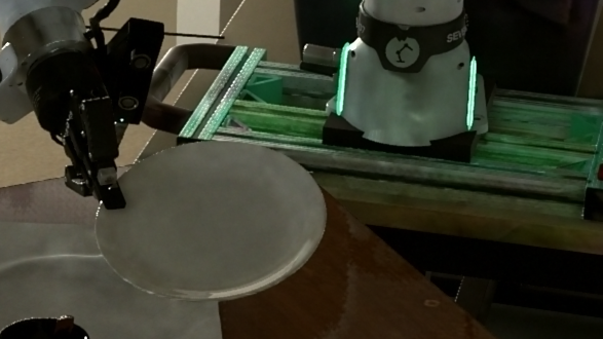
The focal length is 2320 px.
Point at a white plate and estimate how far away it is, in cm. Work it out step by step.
Pixel: (177, 212)
Edge pixels: (95, 221), (325, 221)
Apparent span = 325 − 95 = 230 px
Real span ≈ 22.0 cm
Depth = focal length × real span / apparent span = 2320 × 22.0 / 230 = 221.9 cm
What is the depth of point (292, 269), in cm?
214.7
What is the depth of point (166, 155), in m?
2.280
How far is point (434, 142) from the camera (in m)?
2.612
